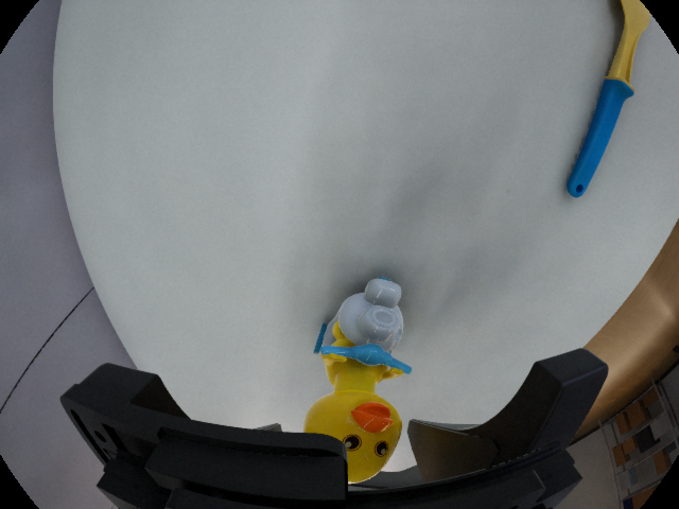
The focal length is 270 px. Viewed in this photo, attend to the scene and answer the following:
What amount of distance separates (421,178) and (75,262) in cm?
37.4

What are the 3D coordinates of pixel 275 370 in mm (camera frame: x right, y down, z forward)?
(-68, 122, 263)

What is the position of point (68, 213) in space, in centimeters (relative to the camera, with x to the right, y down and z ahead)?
(-30.1, -4.5, 19.1)

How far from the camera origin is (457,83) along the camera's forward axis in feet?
0.339

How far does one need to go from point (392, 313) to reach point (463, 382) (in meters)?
0.161

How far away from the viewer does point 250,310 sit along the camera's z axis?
212mm

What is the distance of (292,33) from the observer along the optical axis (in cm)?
10.0

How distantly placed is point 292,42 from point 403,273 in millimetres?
147

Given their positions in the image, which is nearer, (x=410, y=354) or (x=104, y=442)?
(x=104, y=442)

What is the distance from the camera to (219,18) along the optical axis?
0.312 ft

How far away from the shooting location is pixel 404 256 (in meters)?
0.162

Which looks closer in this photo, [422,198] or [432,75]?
[432,75]

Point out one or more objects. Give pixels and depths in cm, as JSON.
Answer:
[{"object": "yellow utensil", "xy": [588, 169], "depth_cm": 10.1}, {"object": "yellow duck toy", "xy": [355, 376], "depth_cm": 14.6}]

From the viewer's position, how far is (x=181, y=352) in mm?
286

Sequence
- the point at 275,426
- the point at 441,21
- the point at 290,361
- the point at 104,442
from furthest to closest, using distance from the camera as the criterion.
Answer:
the point at 290,361 > the point at 275,426 > the point at 441,21 > the point at 104,442

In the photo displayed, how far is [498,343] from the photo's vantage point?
196 mm

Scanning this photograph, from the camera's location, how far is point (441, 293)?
0.174 metres

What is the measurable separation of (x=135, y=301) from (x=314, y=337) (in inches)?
8.42
